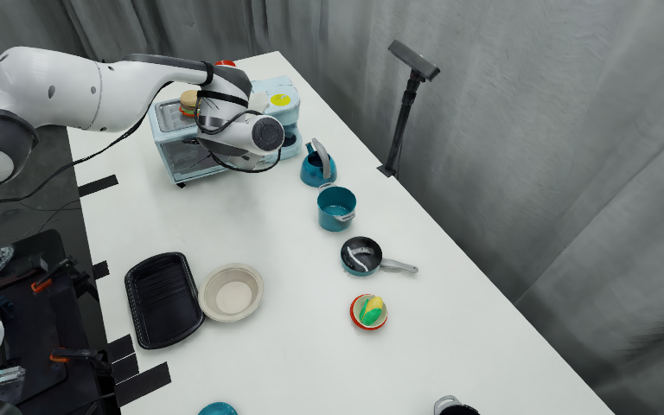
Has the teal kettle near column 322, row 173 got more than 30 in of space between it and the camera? Yes
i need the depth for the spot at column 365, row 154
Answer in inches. Around 51.9 in
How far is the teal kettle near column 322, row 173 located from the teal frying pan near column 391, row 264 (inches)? Around 14.2 in
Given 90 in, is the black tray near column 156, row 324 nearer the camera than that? Yes
